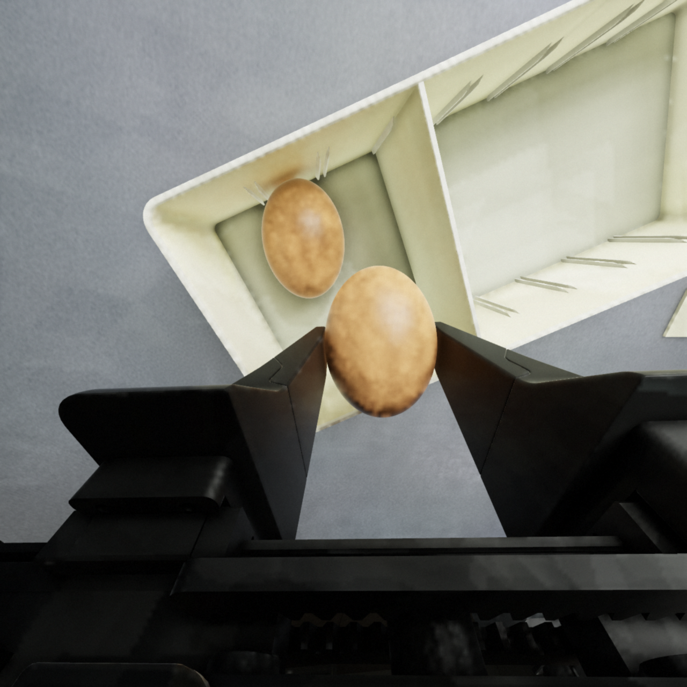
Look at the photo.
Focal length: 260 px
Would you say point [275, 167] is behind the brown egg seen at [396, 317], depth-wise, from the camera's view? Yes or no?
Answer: yes
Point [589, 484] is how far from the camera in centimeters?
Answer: 4.8 cm
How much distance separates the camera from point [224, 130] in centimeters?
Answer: 13.9 cm
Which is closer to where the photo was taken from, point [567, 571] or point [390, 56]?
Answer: point [567, 571]
